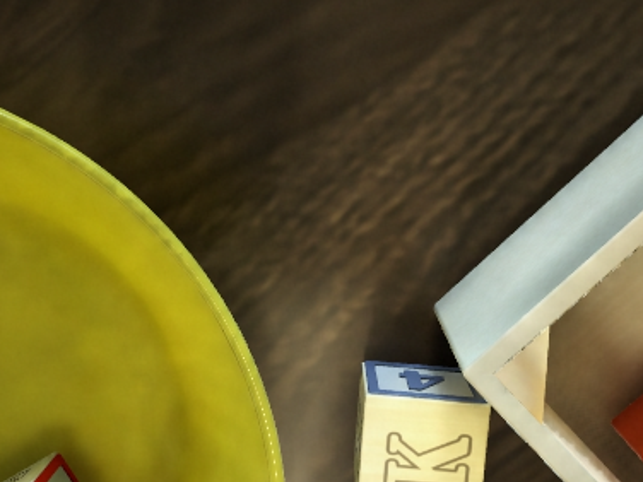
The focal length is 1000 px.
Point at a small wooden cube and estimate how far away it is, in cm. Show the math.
Position in the image: (404, 455)
Edges: (356, 434), (487, 445)
Size in the image = sqrt((487 - 356)**2 + (445 - 434)**2) = 131 px
Physical size ~ 3.2 cm
Distance = focal length * physical size / size in the image = 1000 * 3.2 / 131 = 24.4 cm
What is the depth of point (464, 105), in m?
0.25
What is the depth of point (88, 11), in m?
0.25
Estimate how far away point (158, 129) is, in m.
0.25
